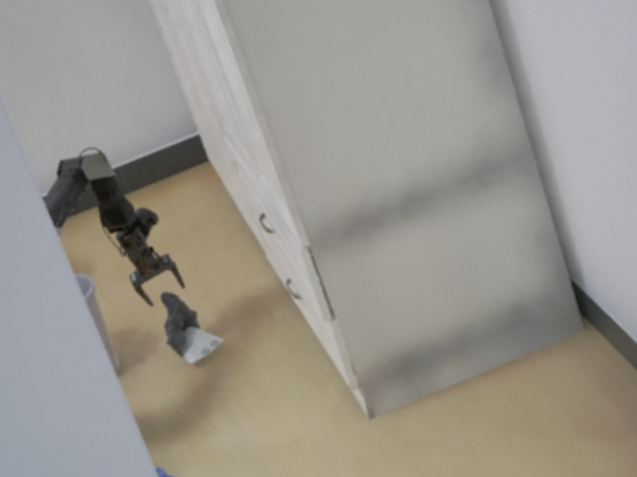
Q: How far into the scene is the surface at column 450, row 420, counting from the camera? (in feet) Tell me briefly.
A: Close to 12.8 ft.
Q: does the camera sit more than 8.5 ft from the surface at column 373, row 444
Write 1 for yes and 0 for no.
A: 1
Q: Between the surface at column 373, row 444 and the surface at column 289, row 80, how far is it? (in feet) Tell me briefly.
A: approx 2.7 ft
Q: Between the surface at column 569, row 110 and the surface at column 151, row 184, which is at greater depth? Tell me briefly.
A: Farther: the surface at column 151, row 184
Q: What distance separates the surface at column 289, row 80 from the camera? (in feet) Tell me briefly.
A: Roughly 12.1 ft from the viewpoint.
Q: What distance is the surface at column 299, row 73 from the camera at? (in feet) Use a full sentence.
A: The camera is 12.1 ft from the surface at column 299, row 73.
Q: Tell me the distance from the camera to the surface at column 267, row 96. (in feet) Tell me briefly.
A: 12.1 ft.
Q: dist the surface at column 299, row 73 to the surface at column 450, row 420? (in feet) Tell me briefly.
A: Close to 2.7 ft.
